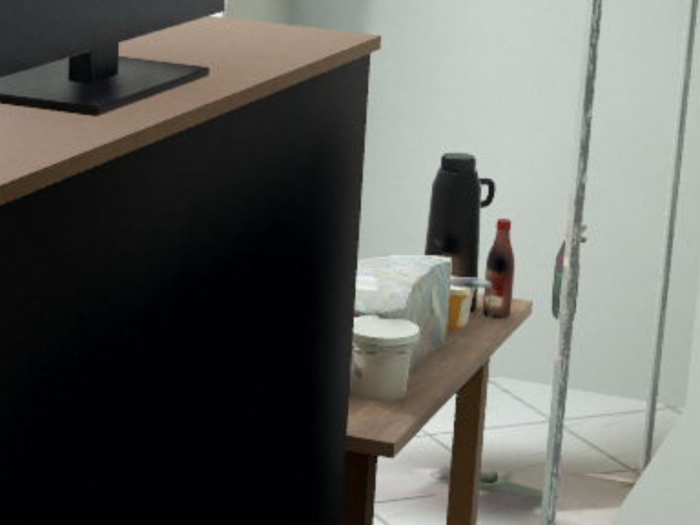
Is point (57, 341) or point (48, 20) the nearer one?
point (57, 341)

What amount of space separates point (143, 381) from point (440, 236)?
1.54 m

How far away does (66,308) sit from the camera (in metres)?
2.21

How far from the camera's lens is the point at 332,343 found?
307.0 centimetres

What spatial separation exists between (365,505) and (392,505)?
1755mm

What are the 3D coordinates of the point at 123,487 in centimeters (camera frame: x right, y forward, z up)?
(-26.4, 242.0, -26.1)

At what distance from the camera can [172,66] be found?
8.618 ft

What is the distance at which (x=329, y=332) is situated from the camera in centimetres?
304.7

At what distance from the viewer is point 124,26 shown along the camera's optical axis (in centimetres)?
254.9

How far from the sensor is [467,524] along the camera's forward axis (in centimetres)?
409.8

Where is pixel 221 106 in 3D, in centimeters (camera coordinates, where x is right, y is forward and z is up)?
(-15.5, 250.9, 18.8)

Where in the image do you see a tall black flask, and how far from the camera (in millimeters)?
(445, 214), 3889 millimeters

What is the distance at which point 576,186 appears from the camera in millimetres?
4229

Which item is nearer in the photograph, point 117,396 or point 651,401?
point 117,396

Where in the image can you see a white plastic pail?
(385, 380)

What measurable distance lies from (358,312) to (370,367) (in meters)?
0.14

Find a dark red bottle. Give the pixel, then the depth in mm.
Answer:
[502, 310], 3923 mm

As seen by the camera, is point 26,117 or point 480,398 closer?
point 26,117

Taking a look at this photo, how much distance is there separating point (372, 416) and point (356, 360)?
0.371ft

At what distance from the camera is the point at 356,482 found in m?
3.34
